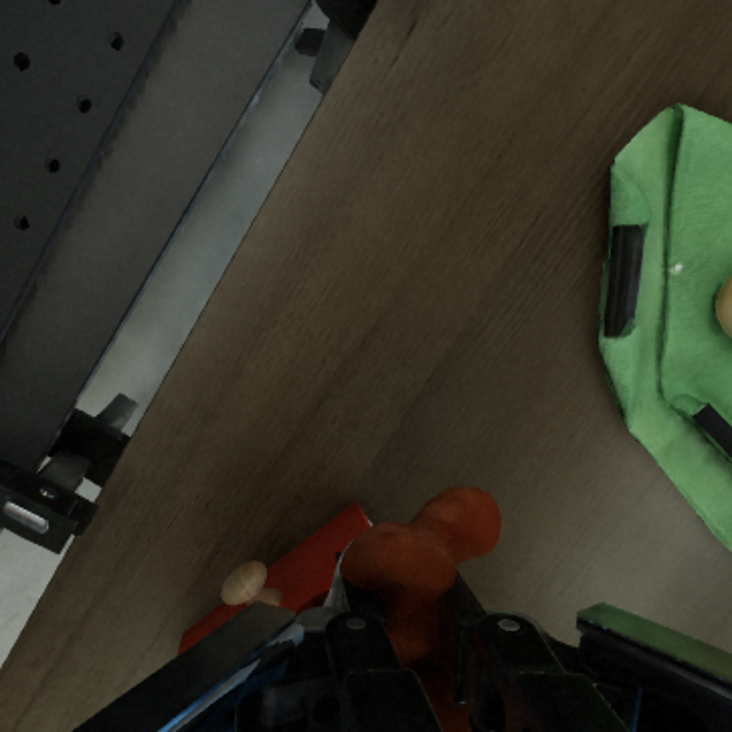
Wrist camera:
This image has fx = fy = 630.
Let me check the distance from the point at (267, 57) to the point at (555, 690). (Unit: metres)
0.25 metres
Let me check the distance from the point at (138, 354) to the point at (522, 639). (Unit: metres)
0.93 metres
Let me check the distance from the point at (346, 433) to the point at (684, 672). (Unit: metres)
0.21 metres
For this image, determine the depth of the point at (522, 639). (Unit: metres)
0.12 metres
